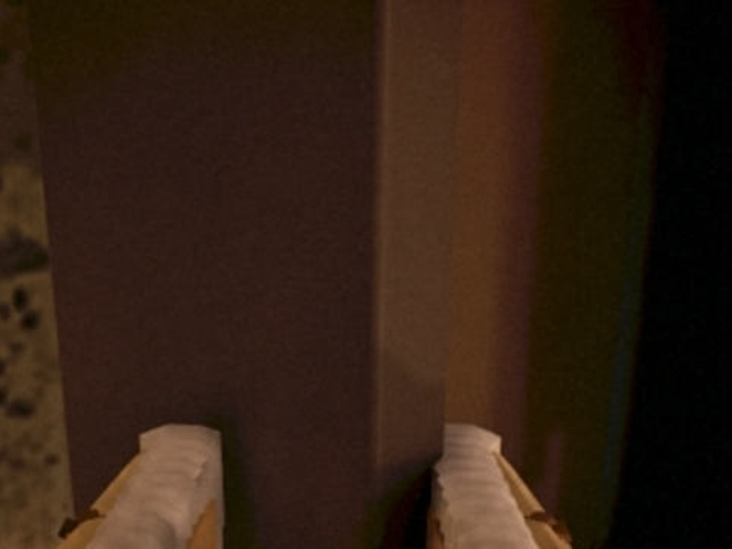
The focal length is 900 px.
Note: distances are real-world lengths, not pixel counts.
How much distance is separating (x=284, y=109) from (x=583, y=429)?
312 millimetres

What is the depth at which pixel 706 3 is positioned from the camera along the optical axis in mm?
412

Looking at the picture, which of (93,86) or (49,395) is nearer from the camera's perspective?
(93,86)

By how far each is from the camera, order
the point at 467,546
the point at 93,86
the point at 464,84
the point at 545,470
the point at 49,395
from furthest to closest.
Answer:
the point at 49,395
the point at 545,470
the point at 464,84
the point at 93,86
the point at 467,546

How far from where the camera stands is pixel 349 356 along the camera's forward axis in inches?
6.09

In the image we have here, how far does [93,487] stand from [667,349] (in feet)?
1.02

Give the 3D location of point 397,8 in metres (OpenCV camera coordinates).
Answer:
(0.005, -0.040, 0.135)

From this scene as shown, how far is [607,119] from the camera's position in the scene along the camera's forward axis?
381 millimetres

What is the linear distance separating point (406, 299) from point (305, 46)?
0.149ft

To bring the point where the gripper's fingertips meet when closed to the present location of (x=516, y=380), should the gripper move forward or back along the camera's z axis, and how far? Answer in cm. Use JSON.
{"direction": "forward", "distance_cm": 18.1}

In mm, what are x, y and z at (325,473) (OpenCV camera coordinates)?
(-8, 37, 167)

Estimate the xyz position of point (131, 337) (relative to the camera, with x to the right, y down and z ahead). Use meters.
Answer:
(-0.058, 0.016, 0.219)

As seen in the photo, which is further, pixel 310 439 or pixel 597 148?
pixel 597 148

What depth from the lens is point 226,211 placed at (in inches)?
6.92

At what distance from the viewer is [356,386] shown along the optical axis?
15.5 centimetres

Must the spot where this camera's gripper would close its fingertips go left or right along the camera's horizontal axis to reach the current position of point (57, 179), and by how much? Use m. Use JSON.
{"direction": "left", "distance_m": 0.072}

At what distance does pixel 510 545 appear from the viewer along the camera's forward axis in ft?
0.42

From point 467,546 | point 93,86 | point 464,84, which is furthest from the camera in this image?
point 464,84

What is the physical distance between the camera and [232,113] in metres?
0.17

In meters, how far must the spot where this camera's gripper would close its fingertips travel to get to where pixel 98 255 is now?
0.07

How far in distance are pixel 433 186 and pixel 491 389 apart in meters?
0.23

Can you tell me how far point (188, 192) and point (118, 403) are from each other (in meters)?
0.07

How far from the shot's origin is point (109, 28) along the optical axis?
0.650 ft

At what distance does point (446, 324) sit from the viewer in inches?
6.29

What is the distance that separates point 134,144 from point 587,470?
1.028ft

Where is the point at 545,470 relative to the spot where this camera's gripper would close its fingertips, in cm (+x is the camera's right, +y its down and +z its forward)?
(9.2, 5.3, 21.2)

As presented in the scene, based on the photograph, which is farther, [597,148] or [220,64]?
[597,148]
